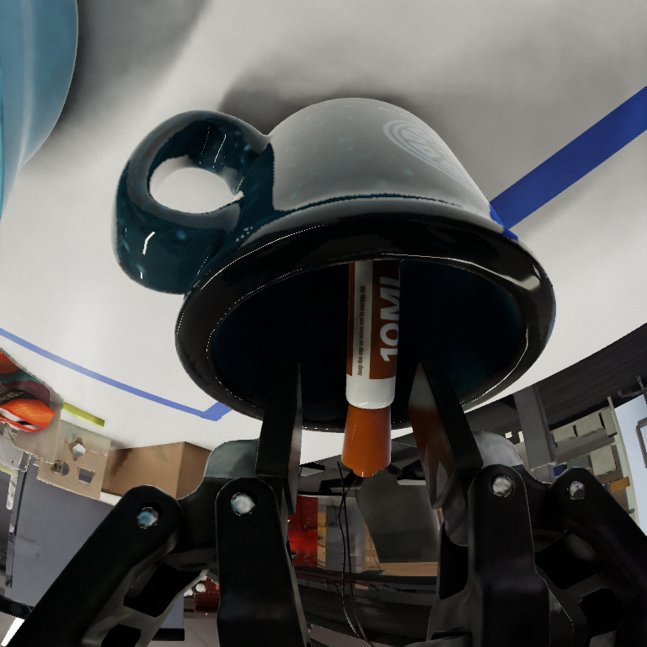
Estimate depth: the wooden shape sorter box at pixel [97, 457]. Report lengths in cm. 52
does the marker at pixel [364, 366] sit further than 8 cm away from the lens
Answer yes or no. Yes
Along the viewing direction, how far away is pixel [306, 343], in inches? 5
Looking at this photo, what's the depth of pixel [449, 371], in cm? 11
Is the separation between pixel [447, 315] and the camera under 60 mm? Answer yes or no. No
